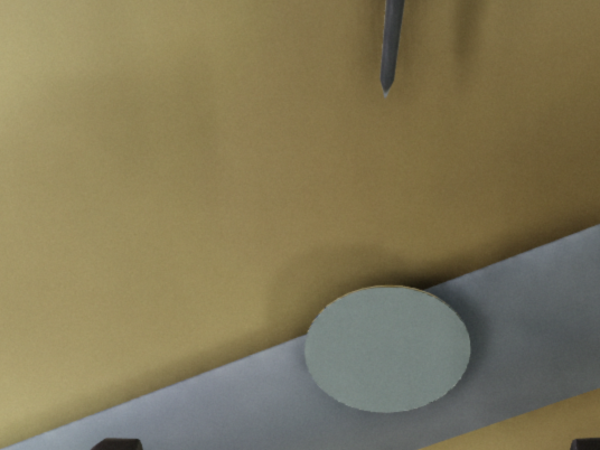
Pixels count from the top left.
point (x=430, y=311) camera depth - 11 cm
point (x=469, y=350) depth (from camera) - 11 cm
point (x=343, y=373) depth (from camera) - 11 cm
